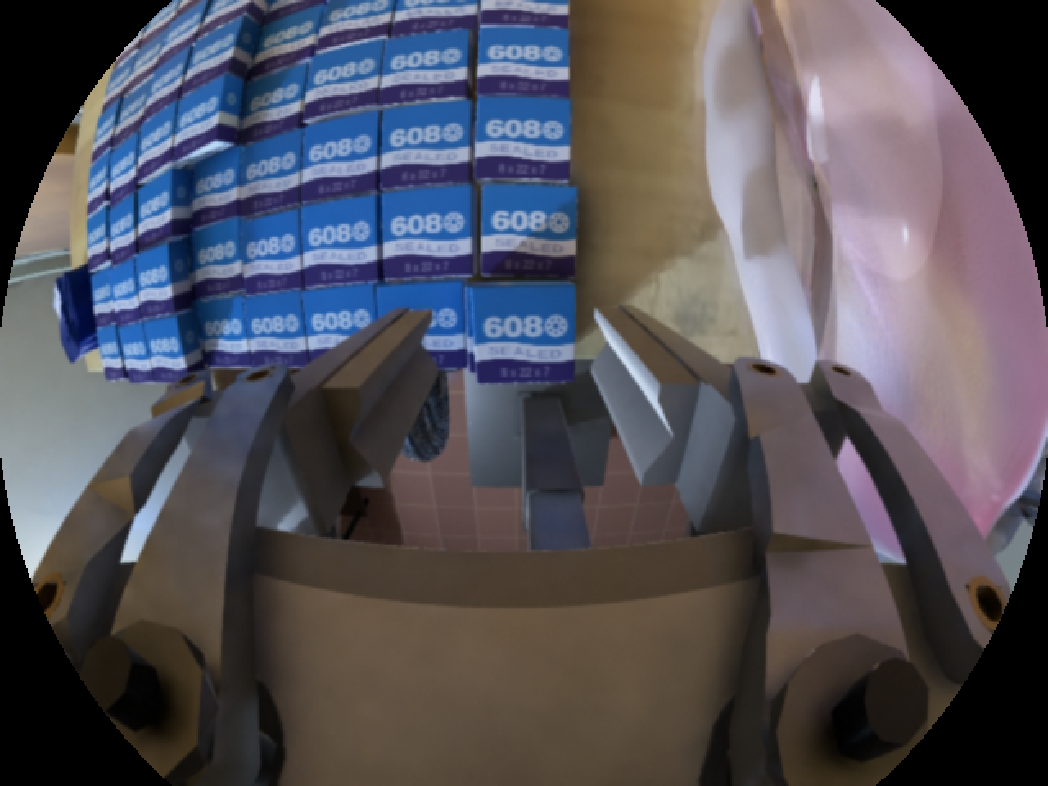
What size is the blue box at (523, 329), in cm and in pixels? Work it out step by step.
Physical size ≈ 3.6 cm
Endpoints: (523, 281), (525, 383)
Apparent size = √((525 − 523)² + (383 − 281)²) = 102 px
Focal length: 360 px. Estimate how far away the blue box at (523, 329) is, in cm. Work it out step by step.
Distance from the camera = focal length × physical size ÷ apparent size = 360 × 3.6 ÷ 102 = 12.7 cm
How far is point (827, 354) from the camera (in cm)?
10.5
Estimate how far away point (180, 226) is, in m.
0.11
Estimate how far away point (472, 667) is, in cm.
1.7
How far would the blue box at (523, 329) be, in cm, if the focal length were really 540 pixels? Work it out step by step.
Distance from the camera = focal length × physical size ÷ apparent size = 540 × 3.6 ÷ 102 = 19.1 cm
